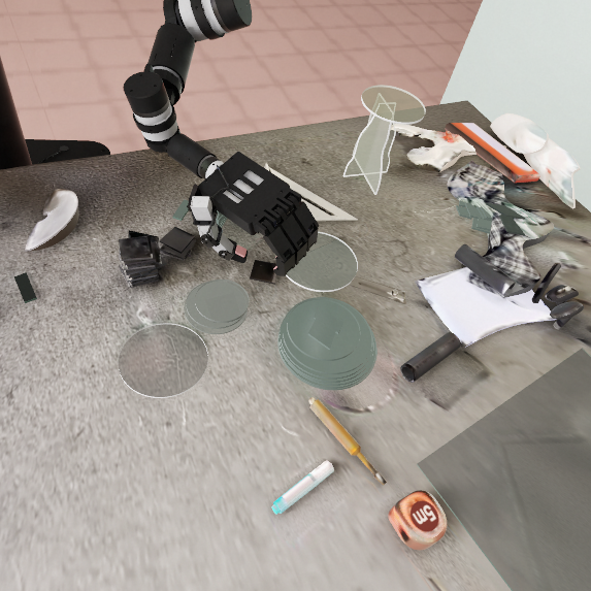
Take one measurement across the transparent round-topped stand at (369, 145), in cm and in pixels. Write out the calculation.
Real size ≈ 23.3 cm
Edges: (352, 176), (402, 88)
Size in the image = √((402 − 352)² + (176 − 88)²) = 101 px
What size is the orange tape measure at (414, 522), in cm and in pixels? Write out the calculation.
Real size ≈ 7.5 cm
Edges: (398, 534), (440, 506)
Size in the image = √((440 − 398)² + (534 − 506)²) = 50 px
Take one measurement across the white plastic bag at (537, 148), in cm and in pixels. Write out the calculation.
Real size ≈ 28.0 cm
Edges: (503, 114), (573, 184)
Size in the image = √((573 − 503)² + (184 − 114)²) = 99 px
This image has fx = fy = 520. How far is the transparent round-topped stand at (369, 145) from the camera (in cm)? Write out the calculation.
Depth = focal length × real size / size in the image = 520 × 23.3 / 101 = 120.0 cm
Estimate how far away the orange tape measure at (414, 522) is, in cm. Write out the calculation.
Depth = focal length × real size / size in the image = 520 × 7.5 / 50 = 78.0 cm
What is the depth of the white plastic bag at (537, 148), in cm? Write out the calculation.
Depth = focal length × real size / size in the image = 520 × 28.0 / 99 = 147.1 cm
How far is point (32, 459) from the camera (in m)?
0.74
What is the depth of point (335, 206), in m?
1.21
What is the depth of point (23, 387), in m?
0.81
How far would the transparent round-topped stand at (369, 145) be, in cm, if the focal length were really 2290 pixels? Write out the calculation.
Depth = focal length × real size / size in the image = 2290 × 23.3 / 101 = 528.3 cm
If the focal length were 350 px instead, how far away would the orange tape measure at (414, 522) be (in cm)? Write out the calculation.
Depth = focal length × real size / size in the image = 350 × 7.5 / 50 = 52.5 cm
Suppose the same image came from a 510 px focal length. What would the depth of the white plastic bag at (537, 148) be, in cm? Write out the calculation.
Depth = focal length × real size / size in the image = 510 × 28.0 / 99 = 144.2 cm
